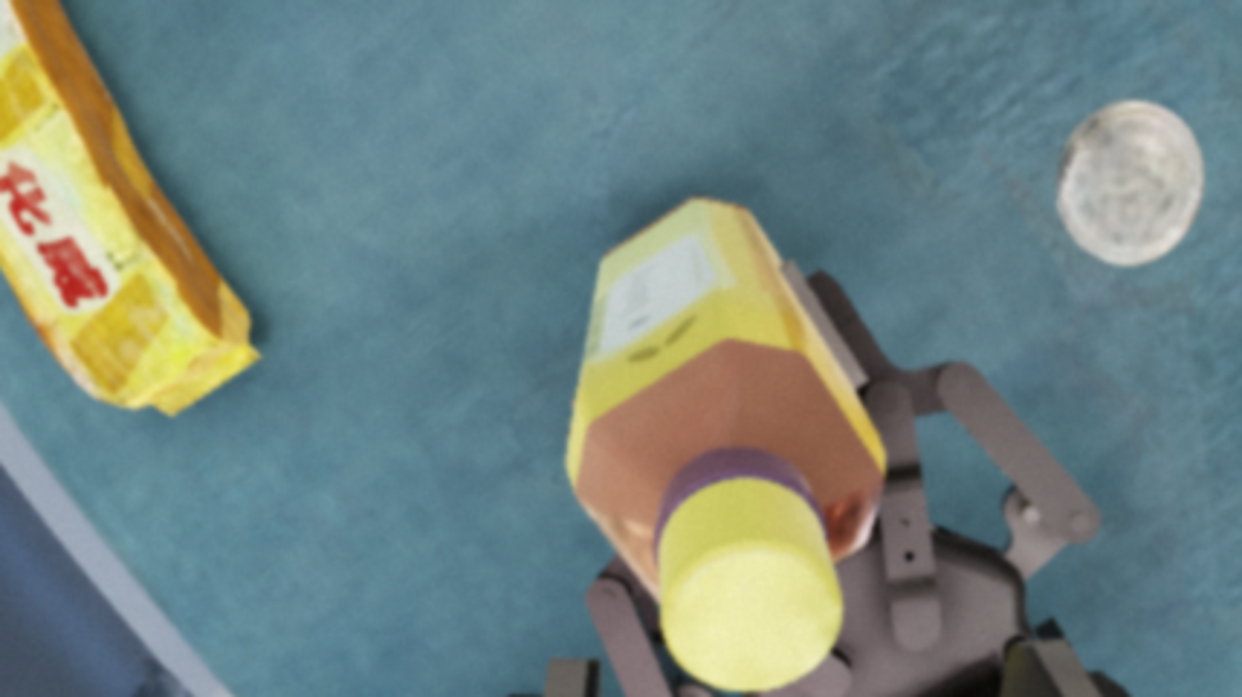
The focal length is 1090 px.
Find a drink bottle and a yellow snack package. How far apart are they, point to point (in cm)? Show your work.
Drink bottle: pixel (748, 365), depth: about 21.1 cm
Yellow snack package: pixel (30, 70), depth: about 33.8 cm
Difference across the image: about 24.9 cm
Depth difference = 33.8 - 21.1 = 12.7 cm
Distance = sqrt(difference across the image^2 + depth difference^2) = sqrt(24.9^2 + 12.7^2) = 28.0 cm
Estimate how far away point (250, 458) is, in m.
0.41
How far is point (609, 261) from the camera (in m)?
0.34
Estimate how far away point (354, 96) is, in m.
0.38
